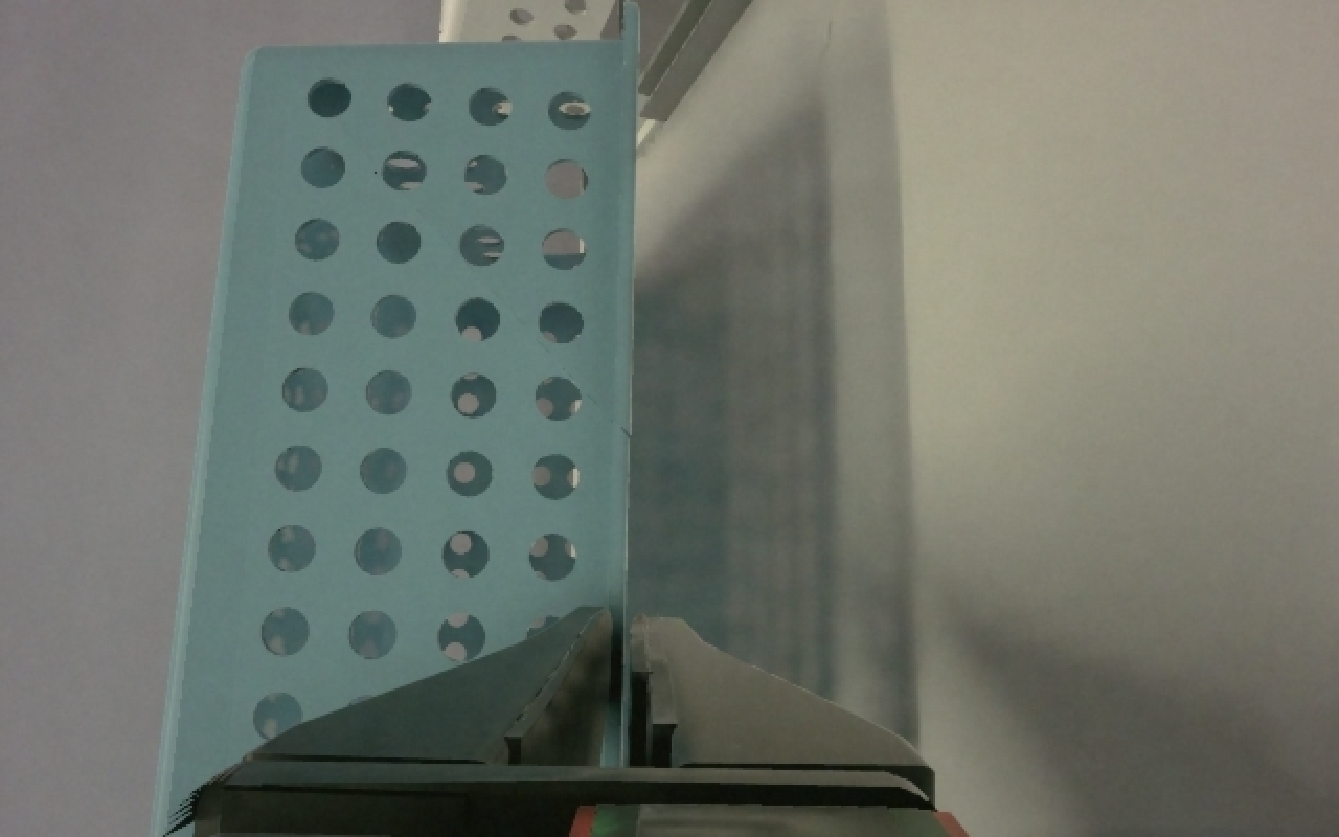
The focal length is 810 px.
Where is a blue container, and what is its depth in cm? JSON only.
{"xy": [373, 461], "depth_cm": 26.9}
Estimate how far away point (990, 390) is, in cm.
15.1
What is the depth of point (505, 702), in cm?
8.6
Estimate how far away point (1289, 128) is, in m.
0.105
